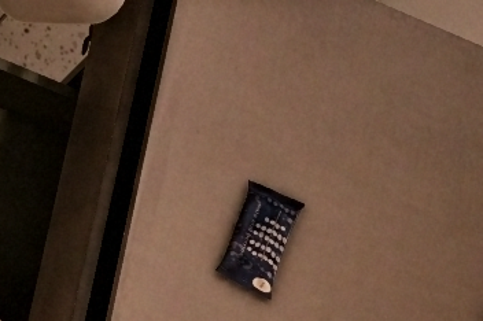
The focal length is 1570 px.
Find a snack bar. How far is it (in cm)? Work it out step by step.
Position in the image: (262, 257)
Edges: (234, 230), (283, 248)
Size in pixels = √((283 − 234)² + (248 − 230)²) = 52 px
True size ≈ 5.7 cm
Depth = focal length × true size / size in pixels = 1570 × 5.7 / 52 = 172.1 cm
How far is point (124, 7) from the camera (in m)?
1.886
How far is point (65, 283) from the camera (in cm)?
172.5
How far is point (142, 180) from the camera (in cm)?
160.9
